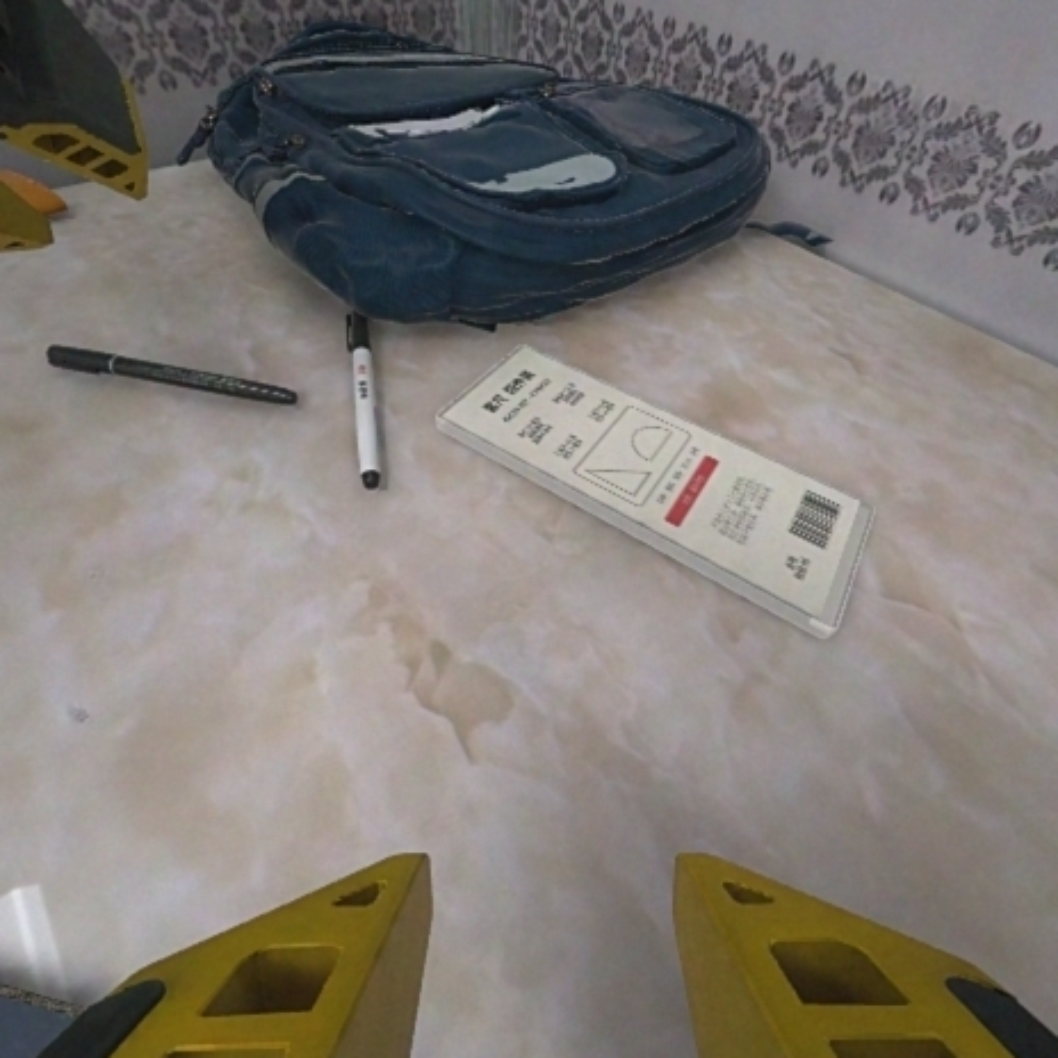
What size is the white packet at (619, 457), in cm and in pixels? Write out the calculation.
Real size ≈ 20.3 cm
Edge pixels: (472, 383), (854, 575)
Size in the image = sqrt((854 - 472)^2 + (575 - 383)^2) = 428 px
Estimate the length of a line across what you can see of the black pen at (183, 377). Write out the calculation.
Real size ≈ 10.1 cm
Edge pixels: (109, 363), (298, 399)
Size in the image = sqrt((298 - 109)^2 + (399 - 363)^2) = 192 px
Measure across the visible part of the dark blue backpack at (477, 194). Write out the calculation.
Real size ≈ 41.8 cm
Edge pixels: (191, 136), (720, 244)
Size in the image = sqrt((720 - 191)^2 + (244 - 136)^2) = 540 px
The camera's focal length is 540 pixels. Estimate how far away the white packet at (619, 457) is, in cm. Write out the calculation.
Depth = focal length * real size / size in the image = 540 * 20.3 / 428 = 25.6 cm
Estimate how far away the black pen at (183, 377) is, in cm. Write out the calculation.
Depth = focal length * real size / size in the image = 540 * 10.1 / 192 = 28.4 cm
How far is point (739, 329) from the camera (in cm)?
35.9
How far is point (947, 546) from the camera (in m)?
0.255
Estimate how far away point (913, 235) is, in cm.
41.9
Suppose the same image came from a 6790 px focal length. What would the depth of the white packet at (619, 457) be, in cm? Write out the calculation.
Depth = focal length * real size / size in the image = 6790 * 20.3 / 428 = 322.0 cm
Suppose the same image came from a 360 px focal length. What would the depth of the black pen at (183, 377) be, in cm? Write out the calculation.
Depth = focal length * real size / size in the image = 360 * 10.1 / 192 = 18.9 cm
